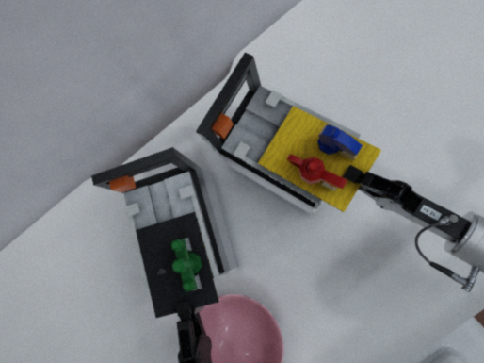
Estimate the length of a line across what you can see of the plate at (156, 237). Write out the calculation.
Actual span ≈ 9.5 cm
Edges: (146, 272), (207, 257)
Apparent span = √((207 − 146)² + (272 − 257)²) = 63 px
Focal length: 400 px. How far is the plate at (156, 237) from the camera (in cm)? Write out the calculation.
Distance from the camera = focal length × actual span / apparent span = 400 × 9.5 / 63 = 60.3 cm
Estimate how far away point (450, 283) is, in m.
0.630
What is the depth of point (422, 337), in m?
0.626
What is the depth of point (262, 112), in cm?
59.4
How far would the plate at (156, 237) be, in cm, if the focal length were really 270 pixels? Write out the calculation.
Distance from the camera = focal length × actual span / apparent span = 270 × 9.5 / 63 = 40.7 cm
